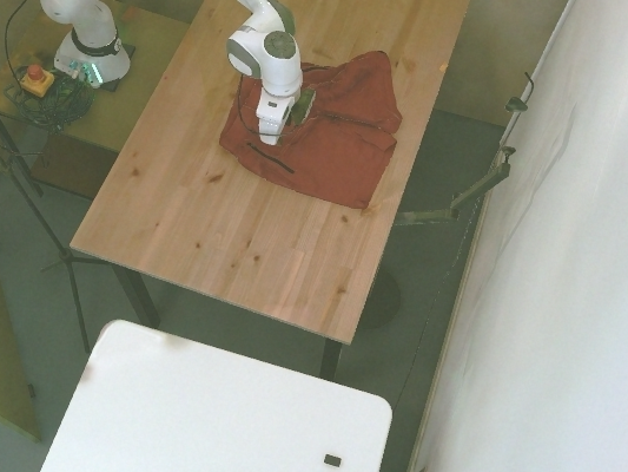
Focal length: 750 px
Between the spot at [183, 34] and the spot at [98, 447], the nearer to the camera turns out to be the spot at [98, 447].
The distance from the camera to the spot at [471, 74] is 2.7 meters.
Along the camera's viewing axis, the emergency stop button at [35, 74] is 2.1 meters out.
